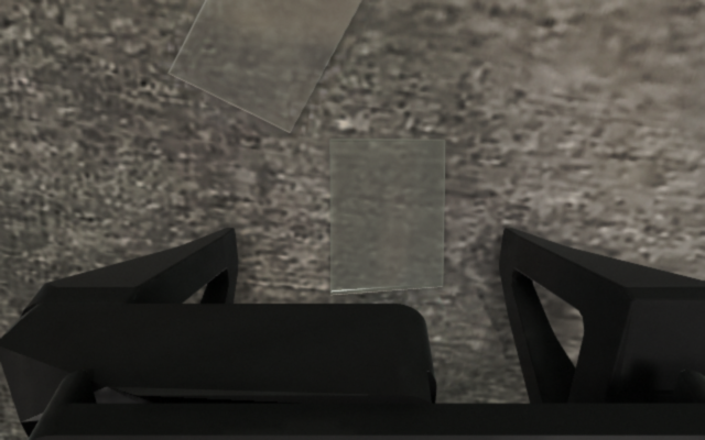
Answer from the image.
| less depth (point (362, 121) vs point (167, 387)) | point (167, 387) |
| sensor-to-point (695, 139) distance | 18.7 cm |
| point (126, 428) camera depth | 8.3 cm |
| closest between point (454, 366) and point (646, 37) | point (646, 37) |
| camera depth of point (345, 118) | 18.5 cm |
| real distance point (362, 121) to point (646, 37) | 8.5 cm |
